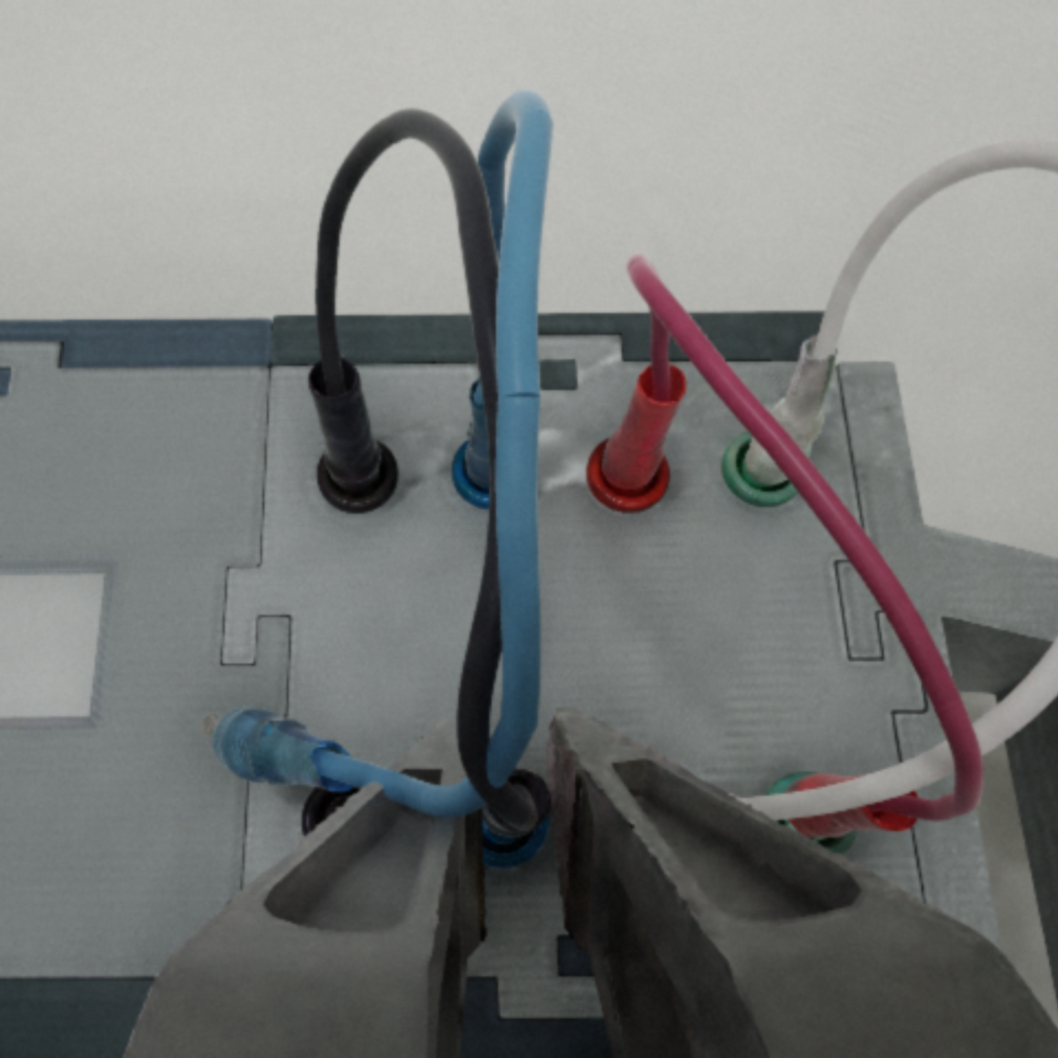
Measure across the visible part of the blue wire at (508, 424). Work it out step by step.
Real span ≈ 5.6 cm
Endpoints: (500, 786), (516, 92)
Span in the image = √((516 − 500)² + (786 − 92)²) = 694 px
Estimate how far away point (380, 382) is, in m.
0.187
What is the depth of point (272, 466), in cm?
18.1
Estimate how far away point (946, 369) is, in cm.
28.2
